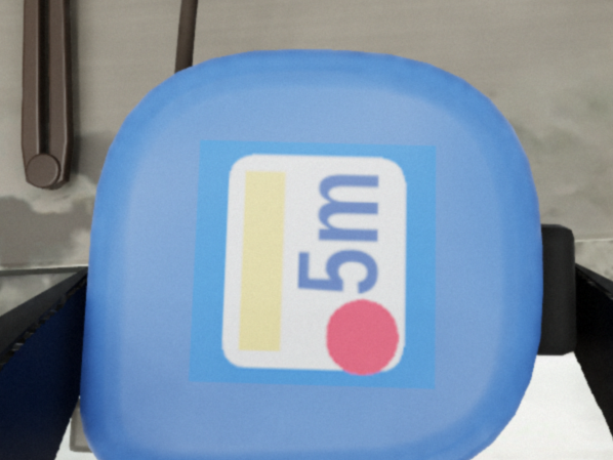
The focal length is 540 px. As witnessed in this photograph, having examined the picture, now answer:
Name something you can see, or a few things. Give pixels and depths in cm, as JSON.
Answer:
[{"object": "blue tape measure", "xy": [258, 266], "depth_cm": 6.8}]

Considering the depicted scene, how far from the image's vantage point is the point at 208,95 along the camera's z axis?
0.07m

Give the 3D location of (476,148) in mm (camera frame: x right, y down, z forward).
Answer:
(22, -10, 68)

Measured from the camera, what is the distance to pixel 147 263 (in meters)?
0.07

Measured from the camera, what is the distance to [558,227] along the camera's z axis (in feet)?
0.24

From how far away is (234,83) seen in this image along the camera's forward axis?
2.72 inches

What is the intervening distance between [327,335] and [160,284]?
0.02 meters

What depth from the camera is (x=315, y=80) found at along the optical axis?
69mm

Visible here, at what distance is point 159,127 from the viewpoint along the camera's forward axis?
2.71 inches

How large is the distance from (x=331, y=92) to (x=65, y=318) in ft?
0.14

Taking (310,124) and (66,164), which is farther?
(66,164)

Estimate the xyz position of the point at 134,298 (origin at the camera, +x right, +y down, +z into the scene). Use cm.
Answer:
(-2.1, 0.8, 6.8)

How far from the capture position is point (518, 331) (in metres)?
0.07

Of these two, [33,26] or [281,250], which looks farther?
[33,26]

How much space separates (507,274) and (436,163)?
0.02 meters

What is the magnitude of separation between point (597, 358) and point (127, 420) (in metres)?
0.06

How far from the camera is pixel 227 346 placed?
0.221 feet
